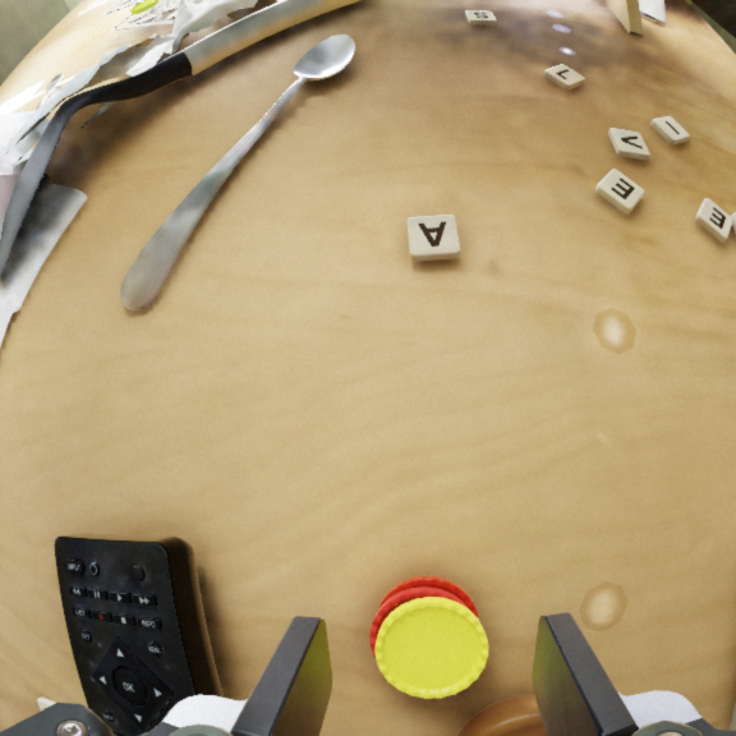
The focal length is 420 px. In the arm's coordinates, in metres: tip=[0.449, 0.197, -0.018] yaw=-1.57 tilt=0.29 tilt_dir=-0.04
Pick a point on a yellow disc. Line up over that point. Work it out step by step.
Yellow disc: at (440, 665)
Going straight down, the gripper lands at: (429, 617)
Gap right in the picture ≈ 0.003 m
Gap up in the picture ≈ -0.015 m
Picture right, in the arm's axes = (cos(yaw), sin(yaw)) = (cos(-1.57), sin(-1.57)) = (0.001, -1.000)
Picture up, in the arm's axes = (-sin(yaw), cos(yaw)) = (1.000, 0.001)
Move = gap right × picture right + gap up × picture up = 0.003 × (0.001, -1.000) + (-0.015) × (1.000, 0.001) = (-0.015, -0.003) m
Target = tip + move = (0.449, 0.197) + (-0.015, -0.003) = (0.434, 0.194) m
Length of the move = √((-0.015)² + (-0.003)²) = 0.015 m
Lined up before moving (within 0.02 m)? 0.015 < 0.02, so yes
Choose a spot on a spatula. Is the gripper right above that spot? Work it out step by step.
Spatula: at (143, 82)
Going straight down, the gripper lands at: (429, 617)
Gap right in the picture ≈ -0.173 m
Gap up in the picture ≈ 0.250 m
Picture right, in the arm's axes = (cos(yaw), sin(yaw)) = (cos(-1.57), sin(-1.57)) = (0.001, -1.000)
Picture up, in the arm's axes = (-sin(yaw), cos(yaw)) = (1.000, 0.001)
Move = gap right × picture right + gap up × picture up = -0.173 × (0.001, -1.000) + 0.250 × (1.000, 0.001) = (0.250, 0.173) m
Target = tip + move = (0.449, 0.197) + (0.250, 0.173) = (0.699, 0.370) m
Length of the move = √(0.250² + 0.173²) = 0.304 m
Lined up (within 0.02 m)? 0.304 ≥ 0.02, so no
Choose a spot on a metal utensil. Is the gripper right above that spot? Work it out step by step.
Metal utensil: at (176, 224)
Going straight down, the gripper lands at: (429, 617)
Gap right in the picture ≈ -0.112 m
Gap up in the picture ≈ 0.142 m
Picture right, in the arm's axes = (cos(yaw), sin(yaw)) = (cos(-1.57), sin(-1.57)) = (0.001, -1.000)
Picture up, in the arm's axes = (-sin(yaw), cos(yaw)) = (1.000, 0.001)
Move = gap right × picture right + gap up × picture up = -0.112 × (0.001, -1.000) + 0.142 × (1.000, 0.001) = (0.142, 0.112) m
Target = tip + move = (0.449, 0.197) + (0.142, 0.112) = (0.591, 0.309) m
Length of the move = √(0.142² + 0.112²) = 0.181 m
Lined up (within 0.02 m)? 0.181 ≥ 0.02, so no
